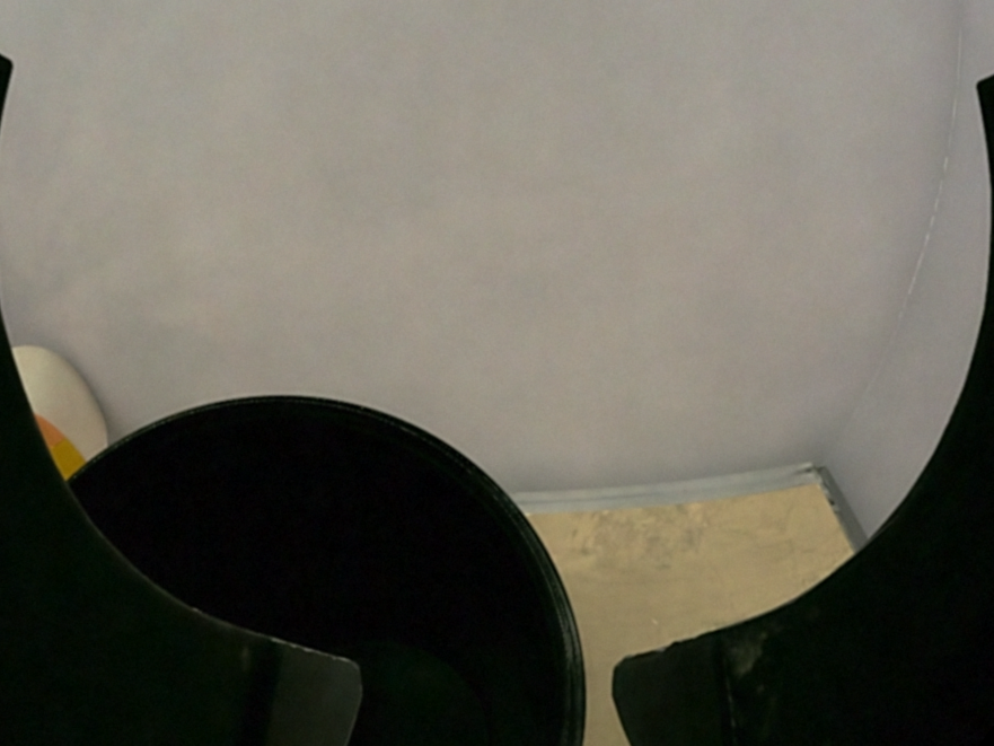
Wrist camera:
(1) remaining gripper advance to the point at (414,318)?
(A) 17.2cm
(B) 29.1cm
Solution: B
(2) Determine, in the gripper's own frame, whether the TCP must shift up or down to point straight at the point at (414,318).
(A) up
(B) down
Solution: A
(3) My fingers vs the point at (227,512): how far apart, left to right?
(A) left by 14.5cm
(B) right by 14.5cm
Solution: A
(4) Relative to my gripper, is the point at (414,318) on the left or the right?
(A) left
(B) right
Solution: A
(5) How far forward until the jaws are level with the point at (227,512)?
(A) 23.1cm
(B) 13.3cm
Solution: B
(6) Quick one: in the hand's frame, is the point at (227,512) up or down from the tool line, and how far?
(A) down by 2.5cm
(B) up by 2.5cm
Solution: A
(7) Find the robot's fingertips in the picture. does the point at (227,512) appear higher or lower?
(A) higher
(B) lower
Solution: A
